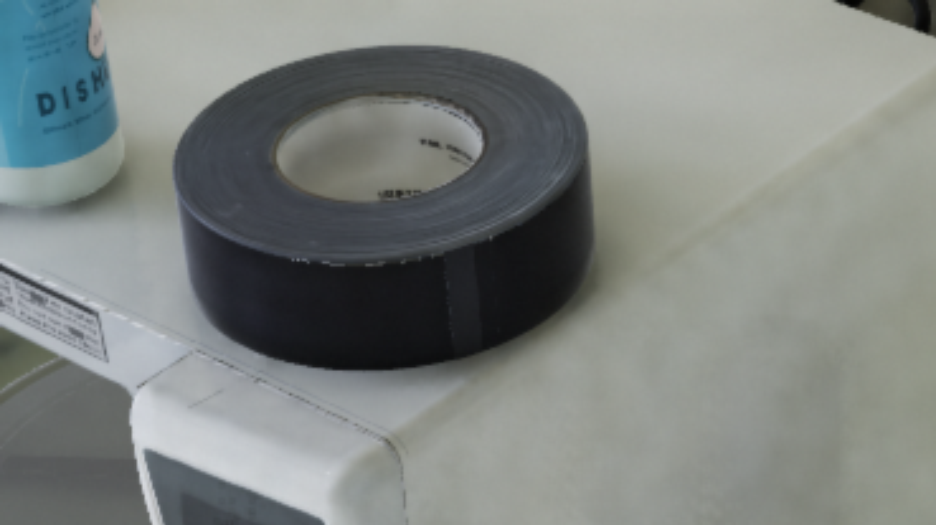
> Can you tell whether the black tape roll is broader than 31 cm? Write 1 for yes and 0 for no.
0
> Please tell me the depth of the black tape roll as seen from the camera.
119.0 cm
